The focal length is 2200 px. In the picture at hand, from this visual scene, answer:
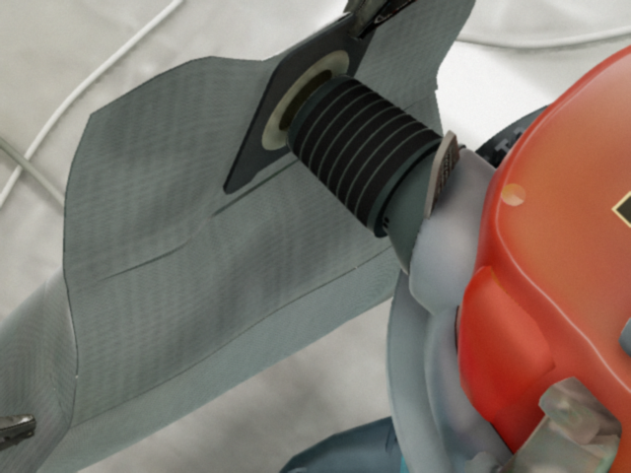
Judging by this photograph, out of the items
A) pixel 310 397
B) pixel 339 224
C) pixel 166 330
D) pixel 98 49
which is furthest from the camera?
pixel 98 49

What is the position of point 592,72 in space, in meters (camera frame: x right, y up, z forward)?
(0.126, 0.075, 1.001)

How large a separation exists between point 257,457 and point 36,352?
0.302 m

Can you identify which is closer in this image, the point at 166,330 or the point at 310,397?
the point at 166,330

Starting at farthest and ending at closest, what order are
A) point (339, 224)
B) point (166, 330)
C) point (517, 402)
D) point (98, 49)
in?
point (98, 49)
point (339, 224)
point (166, 330)
point (517, 402)

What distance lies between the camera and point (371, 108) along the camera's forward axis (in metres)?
1.044

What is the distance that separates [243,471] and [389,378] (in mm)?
336

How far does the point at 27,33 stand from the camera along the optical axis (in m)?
1.502

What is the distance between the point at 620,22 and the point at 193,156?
21.91 inches

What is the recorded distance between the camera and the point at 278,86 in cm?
103.1

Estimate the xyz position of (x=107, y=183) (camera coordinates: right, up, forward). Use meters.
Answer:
(-0.095, 0.024, 1.010)

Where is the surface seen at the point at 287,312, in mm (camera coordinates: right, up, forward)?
(-15, -41, 1176)

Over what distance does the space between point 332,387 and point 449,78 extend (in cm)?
23.7

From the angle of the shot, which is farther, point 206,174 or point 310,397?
point 310,397

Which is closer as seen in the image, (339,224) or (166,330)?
(166,330)

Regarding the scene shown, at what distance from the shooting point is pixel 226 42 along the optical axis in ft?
4.923

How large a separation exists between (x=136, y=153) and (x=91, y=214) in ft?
0.120

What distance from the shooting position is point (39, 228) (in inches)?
56.79

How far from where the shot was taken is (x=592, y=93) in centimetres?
99.5

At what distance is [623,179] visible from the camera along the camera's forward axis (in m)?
0.979

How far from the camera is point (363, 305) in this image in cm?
124.4

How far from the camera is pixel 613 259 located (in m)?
0.966

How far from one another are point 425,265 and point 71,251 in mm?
165
